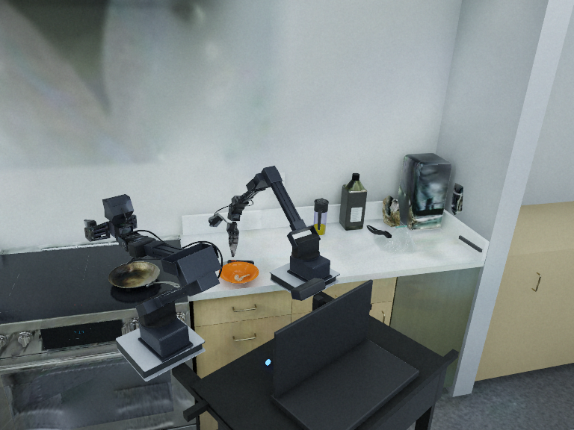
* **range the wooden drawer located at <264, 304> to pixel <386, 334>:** 0.73 m
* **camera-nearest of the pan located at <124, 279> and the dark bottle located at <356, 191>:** The pan
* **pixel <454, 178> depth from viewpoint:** 2.45 m
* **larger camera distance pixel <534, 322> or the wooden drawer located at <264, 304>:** Pixel <534, 322>
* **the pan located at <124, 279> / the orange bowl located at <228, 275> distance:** 0.43 m
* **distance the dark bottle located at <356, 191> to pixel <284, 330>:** 1.40 m
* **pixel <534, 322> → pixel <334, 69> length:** 1.73 m
